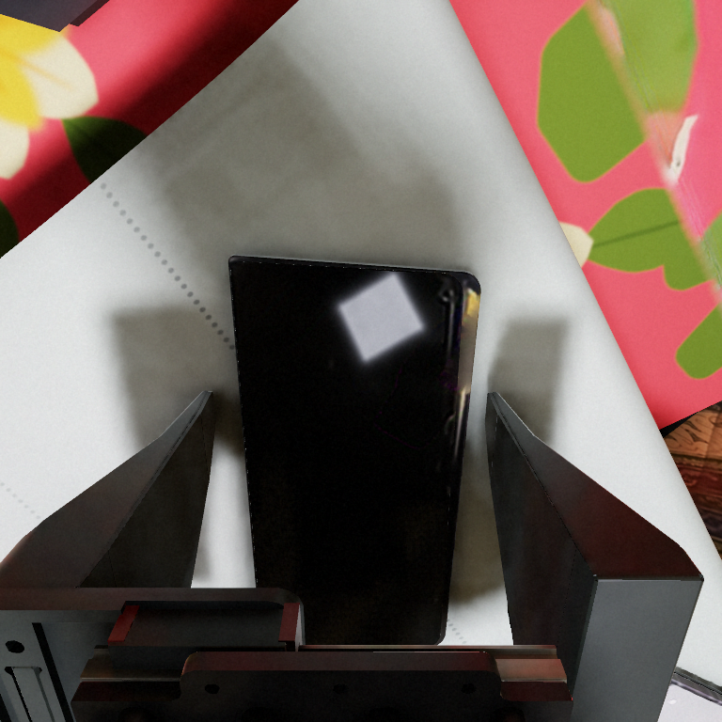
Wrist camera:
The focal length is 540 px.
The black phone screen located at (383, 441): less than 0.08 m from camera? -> No
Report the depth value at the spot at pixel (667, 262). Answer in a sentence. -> The estimated depth of the spot at pixel (667, 262) from the camera is 0.362 m.
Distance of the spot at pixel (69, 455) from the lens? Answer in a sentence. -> The scene depth at the spot at pixel (69, 455) is 0.183 m.
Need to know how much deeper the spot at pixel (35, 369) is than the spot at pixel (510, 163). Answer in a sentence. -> The range offset of the spot at pixel (35, 369) beyond the spot at pixel (510, 163) is 0.024 m.
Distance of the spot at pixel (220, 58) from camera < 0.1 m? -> No
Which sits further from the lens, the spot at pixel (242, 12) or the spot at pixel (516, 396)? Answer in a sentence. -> Between the spot at pixel (516, 396) and the spot at pixel (242, 12), the greater distance from the camera belongs to the spot at pixel (242, 12).
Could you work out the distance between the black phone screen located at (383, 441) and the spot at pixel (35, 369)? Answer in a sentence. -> Between the black phone screen located at (383, 441) and the spot at pixel (35, 369), the distance is 0.111 m.
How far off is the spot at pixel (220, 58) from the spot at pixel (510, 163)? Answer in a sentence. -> The distance of the spot at pixel (510, 163) from the spot at pixel (220, 58) is about 0.211 m.
